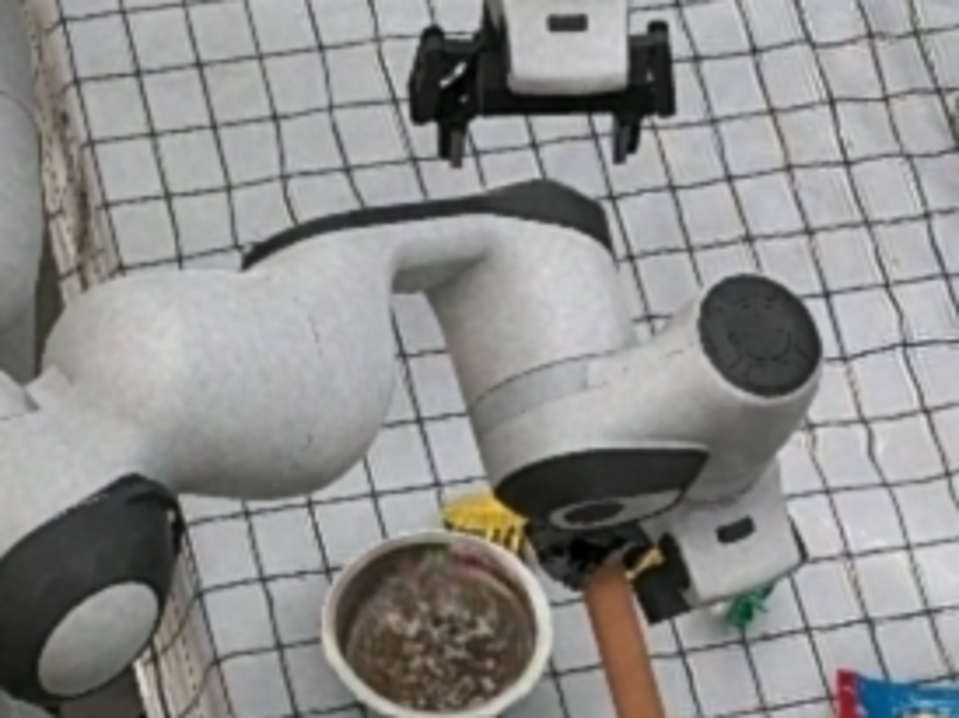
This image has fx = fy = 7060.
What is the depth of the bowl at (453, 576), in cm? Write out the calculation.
Real span ~ 13.5 cm
Edges: (318, 628), (553, 628)
Span in the image = 553 - 318 = 235 px
Distance = focal length * real span / span in the image = 7060 * 13.5 / 235 = 405.6 cm
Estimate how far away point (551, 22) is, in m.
3.779
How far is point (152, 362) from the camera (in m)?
3.329
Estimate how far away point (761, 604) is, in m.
4.145
